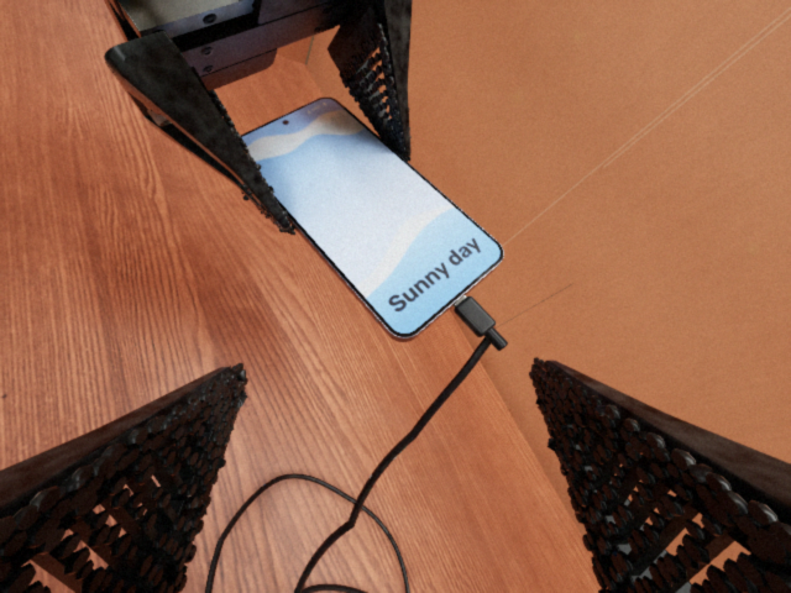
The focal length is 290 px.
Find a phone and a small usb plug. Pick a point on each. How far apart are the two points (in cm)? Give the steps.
Phone: at (360, 239), depth ≈ 15.1 cm
Small usb plug: at (483, 324), depth ≈ 13.8 cm
Offset in the image plane ≈ 7.3 cm
Depth offset = 15.1 - 13.8 = 1.3 cm
Total distance = √(offset in the image plane² + depth offset²) = √(7.3² + 1.3²) = 7.4 cm
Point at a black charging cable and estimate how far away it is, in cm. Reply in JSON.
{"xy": [452, 388], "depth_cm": 14.2}
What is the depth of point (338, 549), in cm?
28.0
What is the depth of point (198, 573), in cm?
22.9
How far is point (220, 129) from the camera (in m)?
0.113
